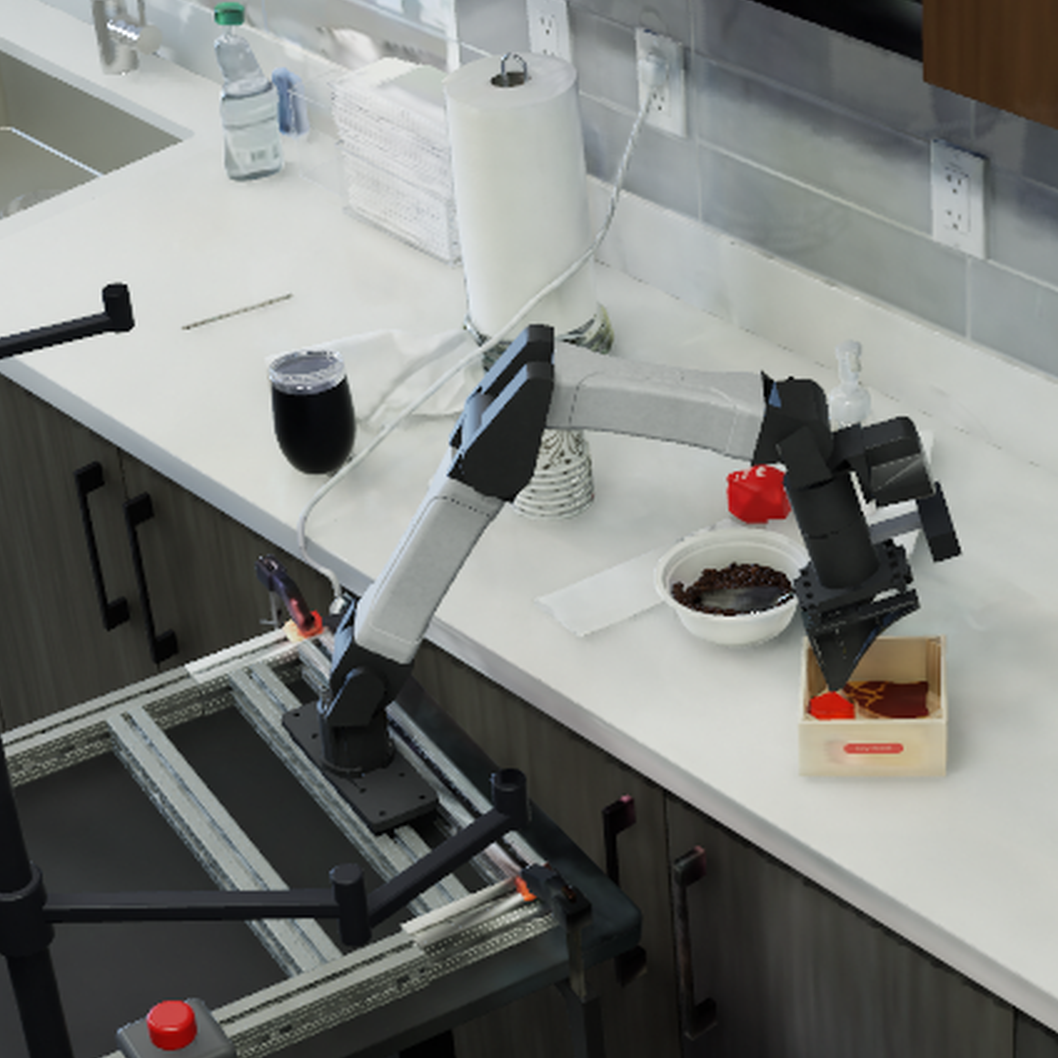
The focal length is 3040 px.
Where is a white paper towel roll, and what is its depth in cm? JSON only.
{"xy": [510, 153], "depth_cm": 319.9}
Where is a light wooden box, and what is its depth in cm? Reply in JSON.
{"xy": [909, 662], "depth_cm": 280.2}
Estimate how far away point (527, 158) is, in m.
3.204
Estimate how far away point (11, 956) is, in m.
2.333
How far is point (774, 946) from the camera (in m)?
2.805
